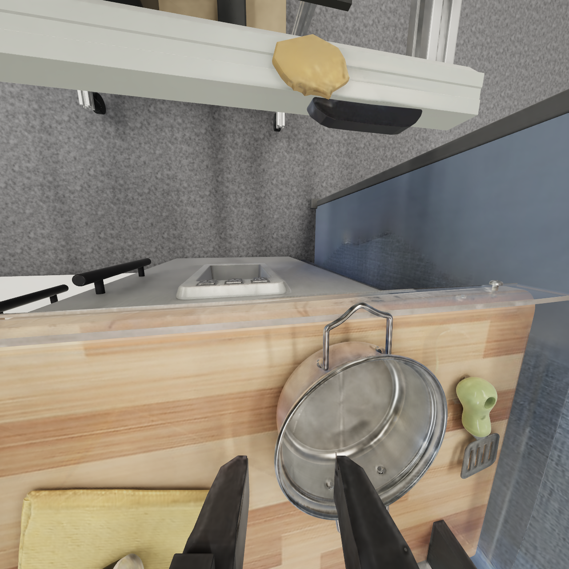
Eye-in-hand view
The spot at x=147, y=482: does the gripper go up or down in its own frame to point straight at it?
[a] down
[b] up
a
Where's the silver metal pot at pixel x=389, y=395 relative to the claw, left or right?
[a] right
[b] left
a
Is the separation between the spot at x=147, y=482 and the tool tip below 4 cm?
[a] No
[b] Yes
a
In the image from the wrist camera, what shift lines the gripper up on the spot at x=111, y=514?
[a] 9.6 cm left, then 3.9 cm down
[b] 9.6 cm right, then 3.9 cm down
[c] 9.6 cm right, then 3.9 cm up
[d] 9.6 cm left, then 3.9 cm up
a
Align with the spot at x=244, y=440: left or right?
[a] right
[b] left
b
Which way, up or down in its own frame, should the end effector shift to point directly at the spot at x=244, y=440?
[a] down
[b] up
a
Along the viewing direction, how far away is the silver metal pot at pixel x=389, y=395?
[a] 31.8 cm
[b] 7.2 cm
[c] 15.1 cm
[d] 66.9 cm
c
